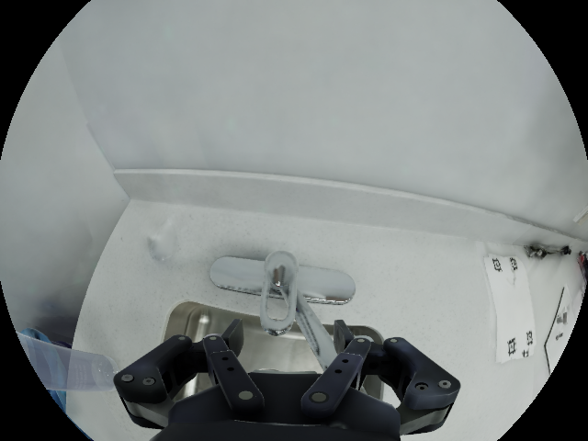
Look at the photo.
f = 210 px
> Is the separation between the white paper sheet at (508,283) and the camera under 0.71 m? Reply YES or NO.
YES
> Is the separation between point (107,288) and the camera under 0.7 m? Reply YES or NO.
YES
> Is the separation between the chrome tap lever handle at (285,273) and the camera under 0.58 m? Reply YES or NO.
YES
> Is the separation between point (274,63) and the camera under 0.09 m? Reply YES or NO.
NO
